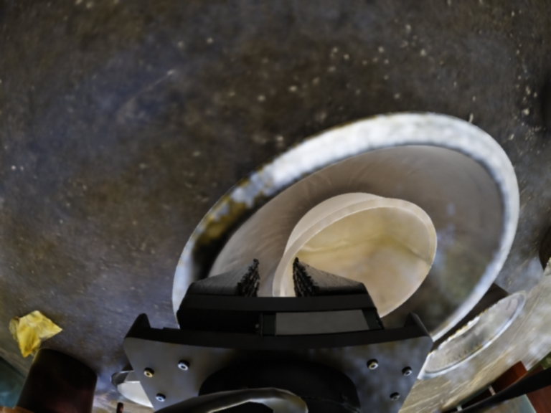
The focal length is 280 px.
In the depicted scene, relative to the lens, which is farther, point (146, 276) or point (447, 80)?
point (146, 276)

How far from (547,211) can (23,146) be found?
569 mm

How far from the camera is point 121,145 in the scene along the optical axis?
5.85 inches

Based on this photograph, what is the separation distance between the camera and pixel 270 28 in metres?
0.127

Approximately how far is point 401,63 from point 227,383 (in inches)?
7.24

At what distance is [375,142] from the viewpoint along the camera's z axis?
0.299 ft

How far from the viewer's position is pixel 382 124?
88 millimetres

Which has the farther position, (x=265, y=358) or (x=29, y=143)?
(x=29, y=143)

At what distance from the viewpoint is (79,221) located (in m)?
0.171

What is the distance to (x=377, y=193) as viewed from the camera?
0.613ft

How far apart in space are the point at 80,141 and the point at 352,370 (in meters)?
0.188

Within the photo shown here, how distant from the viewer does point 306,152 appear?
0.090 m

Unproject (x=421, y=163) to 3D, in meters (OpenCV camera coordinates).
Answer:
(0.090, -0.026, 0.152)

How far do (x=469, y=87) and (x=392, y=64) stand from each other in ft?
0.234

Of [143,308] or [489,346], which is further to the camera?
[489,346]

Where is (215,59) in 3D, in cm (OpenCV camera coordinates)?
(-3.2, -8.0, 13.2)

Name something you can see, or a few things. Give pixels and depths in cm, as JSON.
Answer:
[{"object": "yellow cloth", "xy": [37, 328], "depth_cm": 23.1}]

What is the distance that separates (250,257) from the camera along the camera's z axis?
18.4cm
